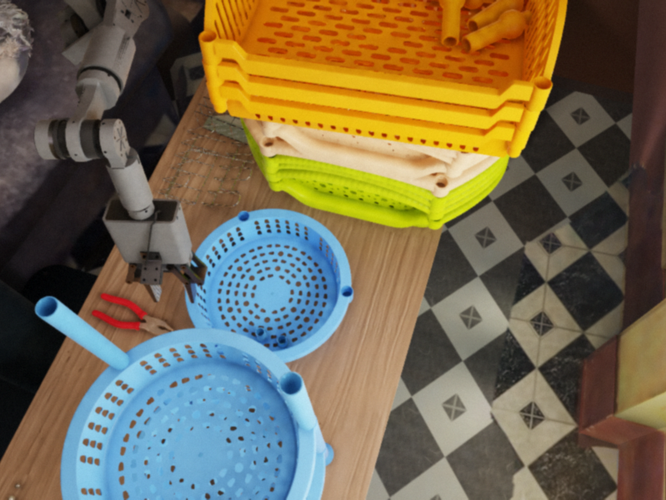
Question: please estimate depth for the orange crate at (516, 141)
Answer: Approximately 0.811 metres.

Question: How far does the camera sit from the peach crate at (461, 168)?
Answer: Around 0.936 metres.

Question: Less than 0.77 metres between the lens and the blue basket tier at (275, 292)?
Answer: no

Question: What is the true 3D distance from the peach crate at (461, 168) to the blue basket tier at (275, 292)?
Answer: Approximately 0.422 metres.

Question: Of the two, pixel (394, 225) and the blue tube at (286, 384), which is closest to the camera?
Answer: Looks like the blue tube at (286, 384).

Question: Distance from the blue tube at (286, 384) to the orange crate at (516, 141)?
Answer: It's about 0.459 metres.

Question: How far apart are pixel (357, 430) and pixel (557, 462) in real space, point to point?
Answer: About 0.907 metres.

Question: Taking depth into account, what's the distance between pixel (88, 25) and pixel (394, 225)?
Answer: Somewhere around 0.596 metres.

